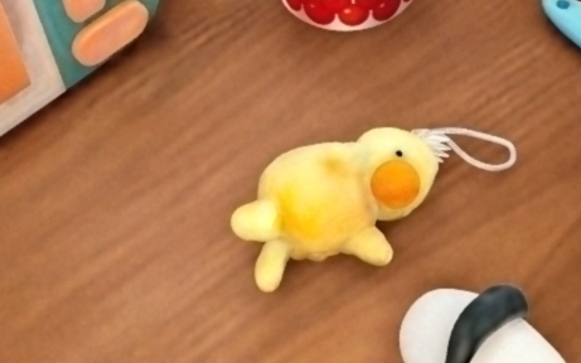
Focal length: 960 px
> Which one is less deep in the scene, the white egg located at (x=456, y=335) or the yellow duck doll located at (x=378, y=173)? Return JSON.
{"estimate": "white egg"}
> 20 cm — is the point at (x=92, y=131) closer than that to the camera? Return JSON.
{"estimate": false}
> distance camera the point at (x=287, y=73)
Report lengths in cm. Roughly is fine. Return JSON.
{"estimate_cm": 41}
